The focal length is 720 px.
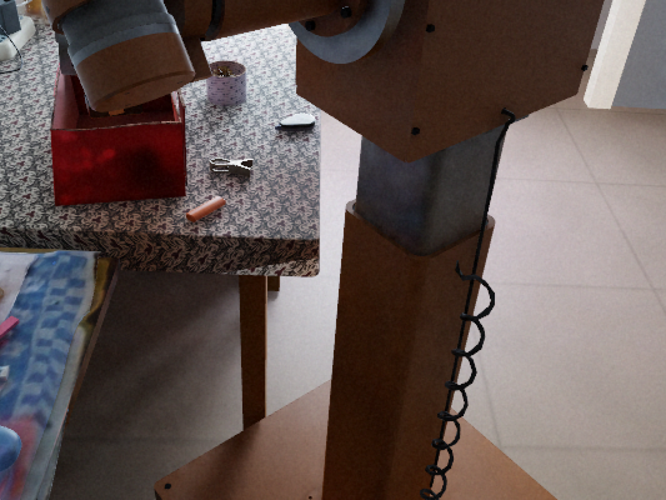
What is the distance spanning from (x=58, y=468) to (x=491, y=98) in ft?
4.372

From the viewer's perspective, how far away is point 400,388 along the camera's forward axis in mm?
946

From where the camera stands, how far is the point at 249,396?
1.415 meters

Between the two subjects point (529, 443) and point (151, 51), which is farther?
point (529, 443)

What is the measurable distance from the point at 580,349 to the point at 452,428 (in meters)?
0.715

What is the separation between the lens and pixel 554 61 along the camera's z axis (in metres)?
0.740

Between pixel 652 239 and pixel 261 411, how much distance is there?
1.602 meters

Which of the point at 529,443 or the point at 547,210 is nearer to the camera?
the point at 529,443

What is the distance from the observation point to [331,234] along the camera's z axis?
2.328 m

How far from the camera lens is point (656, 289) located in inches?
86.87

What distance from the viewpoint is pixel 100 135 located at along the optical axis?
3.480 feet

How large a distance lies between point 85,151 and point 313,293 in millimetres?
1107

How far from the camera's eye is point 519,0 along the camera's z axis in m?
0.648

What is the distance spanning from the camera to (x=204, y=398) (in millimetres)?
1778

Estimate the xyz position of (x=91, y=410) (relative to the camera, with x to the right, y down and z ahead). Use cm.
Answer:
(-56.9, 37.9, 173.1)

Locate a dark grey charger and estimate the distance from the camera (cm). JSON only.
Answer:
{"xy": [8, 8], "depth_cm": 148.0}

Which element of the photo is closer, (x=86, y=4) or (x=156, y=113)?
(x=86, y=4)

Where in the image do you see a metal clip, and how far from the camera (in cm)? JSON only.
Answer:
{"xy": [245, 170], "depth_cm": 120.1}

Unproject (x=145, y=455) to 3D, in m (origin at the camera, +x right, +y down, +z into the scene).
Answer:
(-0.420, 0.461, 1.641)
